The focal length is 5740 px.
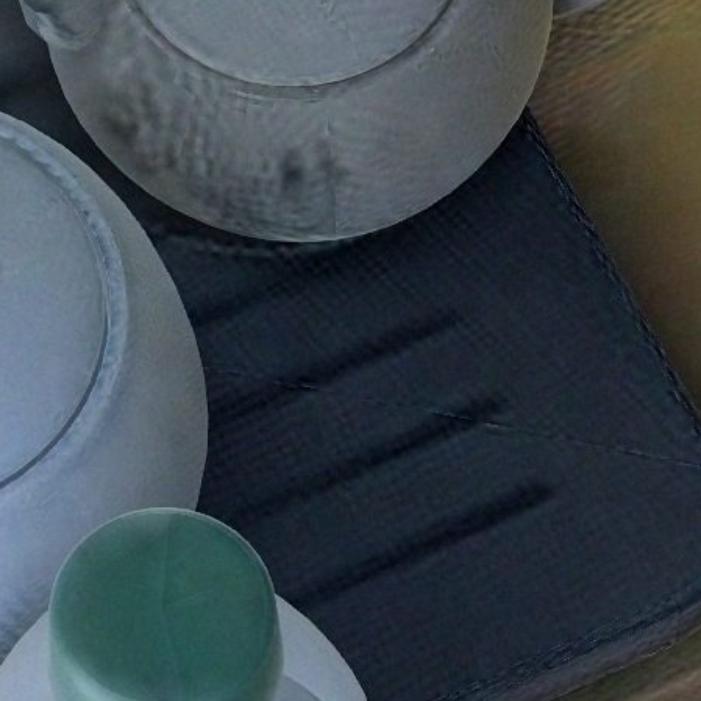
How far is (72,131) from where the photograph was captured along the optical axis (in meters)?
1.071

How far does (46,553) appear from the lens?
96.4 centimetres

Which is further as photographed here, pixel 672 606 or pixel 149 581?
pixel 672 606

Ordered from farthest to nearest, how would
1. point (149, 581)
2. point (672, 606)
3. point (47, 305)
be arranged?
point (672, 606) → point (47, 305) → point (149, 581)

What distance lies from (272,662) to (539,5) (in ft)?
0.844

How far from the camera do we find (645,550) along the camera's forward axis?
1036 millimetres

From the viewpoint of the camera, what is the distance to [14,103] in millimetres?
1073

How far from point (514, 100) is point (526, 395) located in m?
0.054

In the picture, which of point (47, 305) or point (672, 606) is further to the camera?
point (672, 606)

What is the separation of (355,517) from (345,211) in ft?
0.181

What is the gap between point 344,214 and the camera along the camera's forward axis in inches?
40.89

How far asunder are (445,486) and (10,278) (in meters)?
0.112

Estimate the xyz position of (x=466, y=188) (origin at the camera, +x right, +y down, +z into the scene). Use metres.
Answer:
(0.021, -0.030, 1.066)

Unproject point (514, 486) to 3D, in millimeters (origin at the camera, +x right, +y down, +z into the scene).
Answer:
(30, 25, 1041)

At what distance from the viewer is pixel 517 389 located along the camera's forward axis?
104.9 cm

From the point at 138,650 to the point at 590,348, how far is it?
0.256 m

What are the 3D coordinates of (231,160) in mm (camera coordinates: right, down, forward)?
(-21, -34, 1030)

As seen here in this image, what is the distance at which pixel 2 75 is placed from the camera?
1.076m

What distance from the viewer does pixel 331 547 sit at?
3.399ft

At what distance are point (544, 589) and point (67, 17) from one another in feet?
0.437

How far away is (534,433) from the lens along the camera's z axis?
1.045m

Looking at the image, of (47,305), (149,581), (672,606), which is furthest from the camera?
(672,606)
